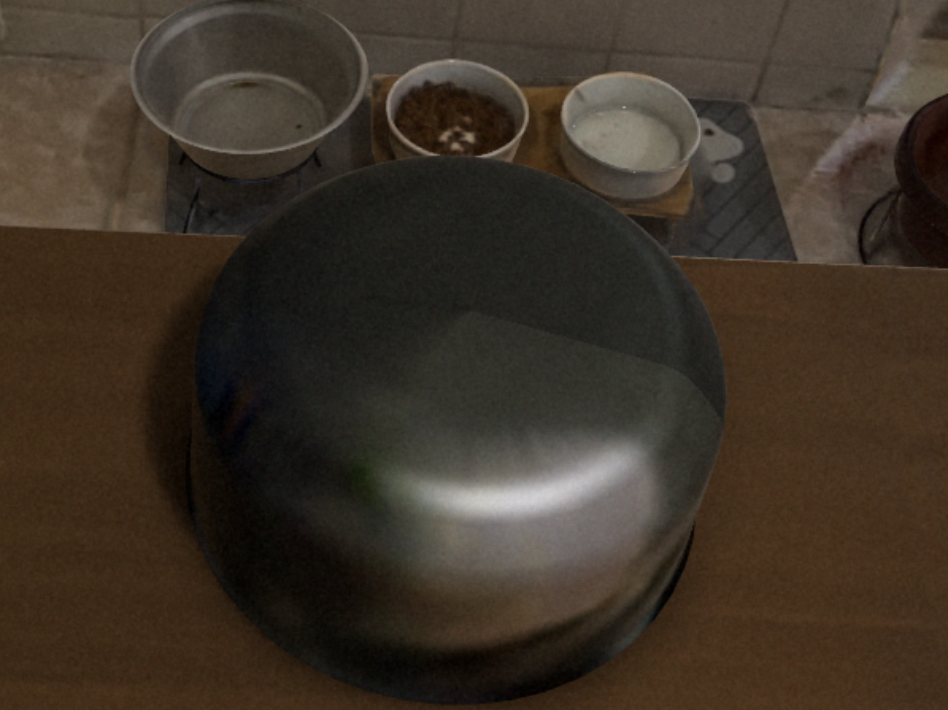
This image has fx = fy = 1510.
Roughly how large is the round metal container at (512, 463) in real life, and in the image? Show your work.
True size: about 12.1 cm
Edges: (382, 693), (515, 163)
Size in the image = sqrt((515 - 382)^2 + (693 - 163)^2) = 546 px
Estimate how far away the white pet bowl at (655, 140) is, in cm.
137.9
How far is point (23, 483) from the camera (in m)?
0.355
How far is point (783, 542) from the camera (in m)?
0.358
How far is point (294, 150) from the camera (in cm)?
125.1
